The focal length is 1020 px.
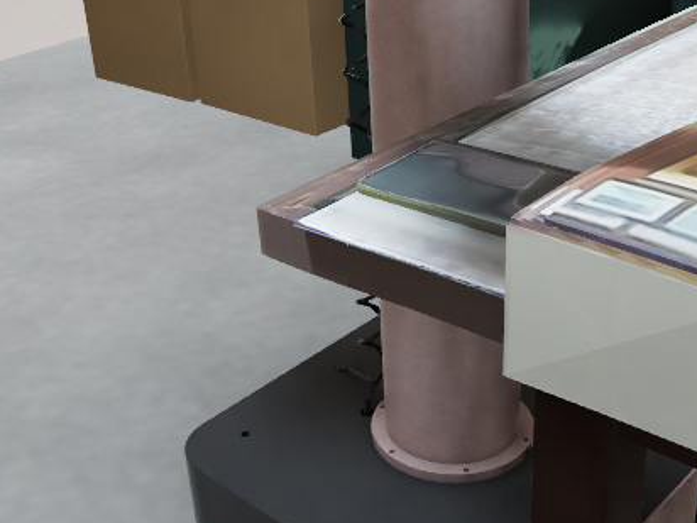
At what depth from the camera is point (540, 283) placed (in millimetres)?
388

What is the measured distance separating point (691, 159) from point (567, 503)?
224 mm

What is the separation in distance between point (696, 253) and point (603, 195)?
51mm

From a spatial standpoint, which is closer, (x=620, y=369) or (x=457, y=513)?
(x=620, y=369)

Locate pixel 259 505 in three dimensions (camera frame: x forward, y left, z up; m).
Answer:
(1.129, 0.098, -0.268)

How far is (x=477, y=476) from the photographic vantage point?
1.146 metres

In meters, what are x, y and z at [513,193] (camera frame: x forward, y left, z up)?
(0.553, -0.088, 0.036)

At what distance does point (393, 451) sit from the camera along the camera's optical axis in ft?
3.894

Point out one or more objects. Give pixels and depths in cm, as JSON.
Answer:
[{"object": "dark grey flat panel", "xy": [444, 193], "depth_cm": 56.1}]

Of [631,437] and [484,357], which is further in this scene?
[484,357]

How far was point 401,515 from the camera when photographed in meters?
1.105

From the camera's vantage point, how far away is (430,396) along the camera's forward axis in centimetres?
112.3

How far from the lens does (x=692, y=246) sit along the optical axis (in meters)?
0.356

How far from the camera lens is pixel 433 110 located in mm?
971

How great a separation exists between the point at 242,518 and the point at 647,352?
2.828 feet

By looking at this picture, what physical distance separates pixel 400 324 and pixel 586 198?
2.362 ft

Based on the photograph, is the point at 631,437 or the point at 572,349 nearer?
the point at 572,349

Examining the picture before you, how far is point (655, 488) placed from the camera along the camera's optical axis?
1.127 metres
